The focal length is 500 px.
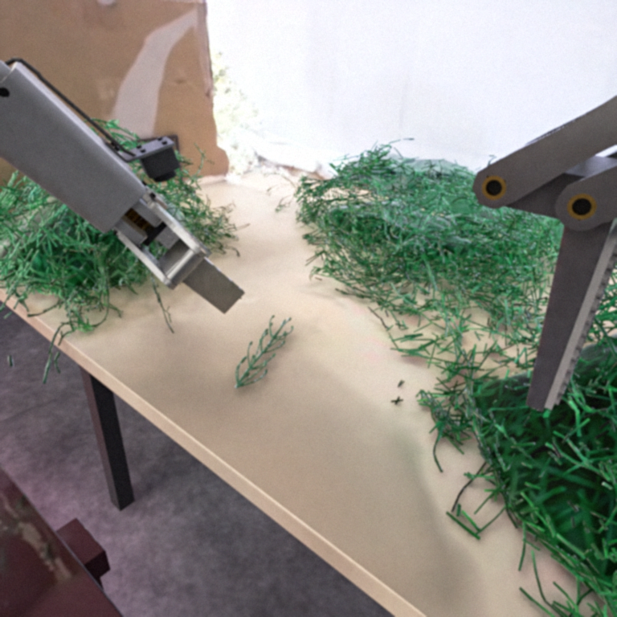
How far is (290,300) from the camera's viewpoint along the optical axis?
1.817 ft

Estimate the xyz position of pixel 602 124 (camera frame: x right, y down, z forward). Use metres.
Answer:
(0.062, -0.038, 0.104)

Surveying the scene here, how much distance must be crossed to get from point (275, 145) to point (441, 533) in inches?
35.98

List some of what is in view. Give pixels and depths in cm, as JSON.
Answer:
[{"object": "green plant stem", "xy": [244, 358], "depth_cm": 42.6}]

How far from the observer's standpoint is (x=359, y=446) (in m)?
0.364

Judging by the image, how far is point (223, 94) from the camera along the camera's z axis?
40.68 inches

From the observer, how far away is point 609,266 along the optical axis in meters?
0.120

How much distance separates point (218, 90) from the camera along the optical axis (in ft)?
3.382

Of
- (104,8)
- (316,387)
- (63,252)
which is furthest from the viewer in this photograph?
(104,8)

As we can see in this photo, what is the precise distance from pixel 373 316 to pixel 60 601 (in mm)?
439

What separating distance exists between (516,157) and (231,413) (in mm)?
317

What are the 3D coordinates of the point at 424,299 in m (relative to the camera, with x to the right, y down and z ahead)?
(0.131, -0.010, 0.561)

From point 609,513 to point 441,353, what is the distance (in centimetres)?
20.5

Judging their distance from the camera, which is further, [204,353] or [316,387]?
[204,353]

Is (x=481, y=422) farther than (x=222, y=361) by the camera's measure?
No

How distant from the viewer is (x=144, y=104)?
0.793 metres

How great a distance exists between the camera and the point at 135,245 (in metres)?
0.331

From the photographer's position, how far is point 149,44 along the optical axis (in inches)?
30.06
